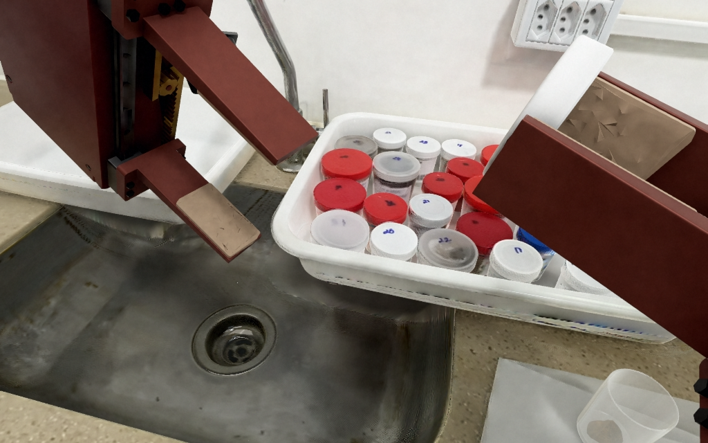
Question: What's the range from the camera to the spot at [207, 300] (inches)? No need to be exact. Leave out the unit.
Answer: 20

Question: Please tell me the depth of the spot at [157, 169] as seen from the camera. I need it in inches. No need to be exact. Leave out the unit.
Answer: 8

Question: Depth reading at the translucent sample container at [610, 410] (inches)? No need to be exact. Leave out the unit.
Answer: 10

Question: The spot at [92, 99] vs the bent metal tube at [290, 82], which is nearer the lens?
Answer: spot at [92, 99]

Question: The sink drain strainer at [245, 348] vs the spot at [151, 50]: how much deeper into the scene is the first (inches)? No need to be exact. Leave out the unit.
Answer: 12

Question: Please report the distance between the lens and the spot at [565, 128]. I need it in inches. No need to be exact. Leave out the unit.
Answer: 5

Question: From the viewpoint of this shot, is the spot at [28, 326] under 8 in away?
Answer: Nope

